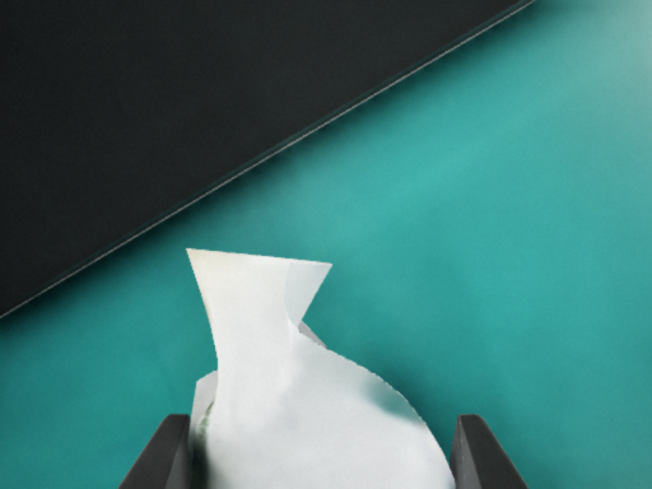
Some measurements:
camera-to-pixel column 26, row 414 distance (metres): 0.150
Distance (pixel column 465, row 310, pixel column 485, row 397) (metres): 0.018
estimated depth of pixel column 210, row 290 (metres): 0.099
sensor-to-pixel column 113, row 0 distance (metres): 0.128
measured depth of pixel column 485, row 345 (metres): 0.148
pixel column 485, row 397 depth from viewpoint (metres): 0.149
